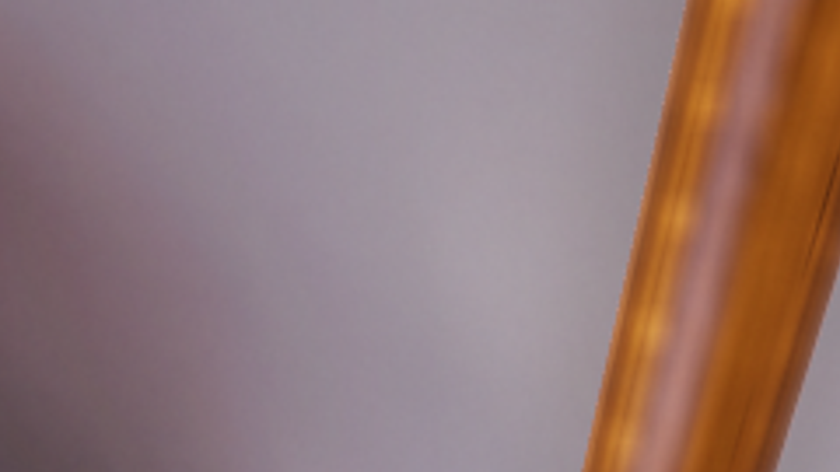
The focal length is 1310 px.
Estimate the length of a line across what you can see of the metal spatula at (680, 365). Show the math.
Actual size ≈ 2.1 cm
Edge pixels: (609, 344), (801, 402)
Size in pixels = sqrt((801 - 609)^2 + (402 - 344)^2) = 201 px
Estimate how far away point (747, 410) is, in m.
0.129
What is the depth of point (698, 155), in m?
0.121
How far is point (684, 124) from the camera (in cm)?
12.1
